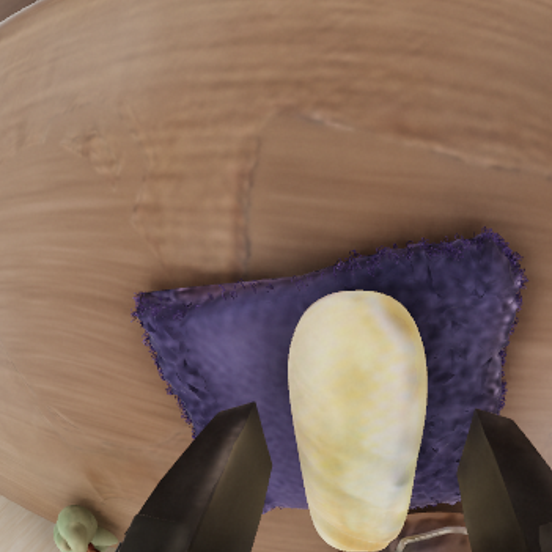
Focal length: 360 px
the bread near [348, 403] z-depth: 6.7 centimetres.
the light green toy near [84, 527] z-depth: 17.9 centimetres.
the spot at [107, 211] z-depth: 10.5 centimetres.
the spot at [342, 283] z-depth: 8.3 centimetres.
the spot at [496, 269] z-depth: 7.1 centimetres.
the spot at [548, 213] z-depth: 7.4 centimetres.
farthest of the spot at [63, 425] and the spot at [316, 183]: The spot at [63, 425].
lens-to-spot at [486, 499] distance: 5.1 centimetres.
